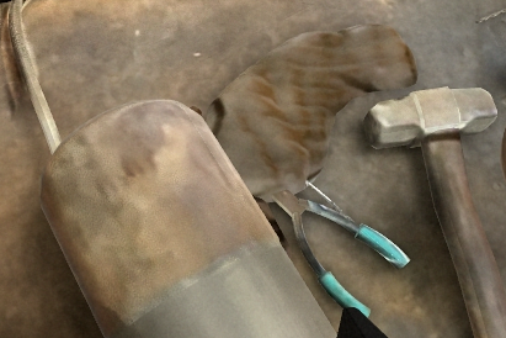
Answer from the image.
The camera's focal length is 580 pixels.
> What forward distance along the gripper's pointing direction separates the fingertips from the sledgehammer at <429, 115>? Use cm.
The sledgehammer at <429, 115> is 32.9cm ahead.
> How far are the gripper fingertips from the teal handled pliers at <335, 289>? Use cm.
Estimated at 34.2cm.
